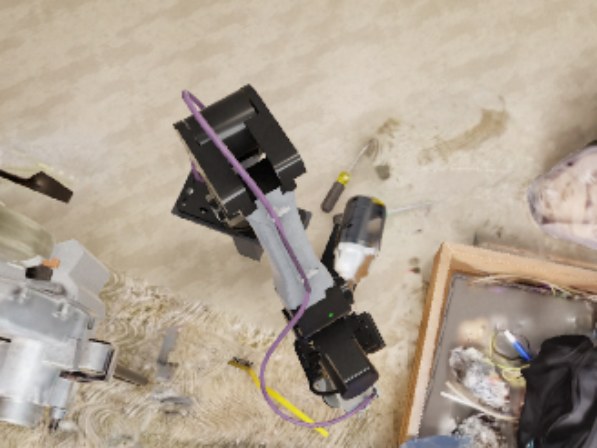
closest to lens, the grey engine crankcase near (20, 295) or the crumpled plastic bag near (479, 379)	The grey engine crankcase.
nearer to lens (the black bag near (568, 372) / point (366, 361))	Point (366, 361).
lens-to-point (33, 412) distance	38.1 inches.
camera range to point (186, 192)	44.3 inches.
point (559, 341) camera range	45.8 inches.
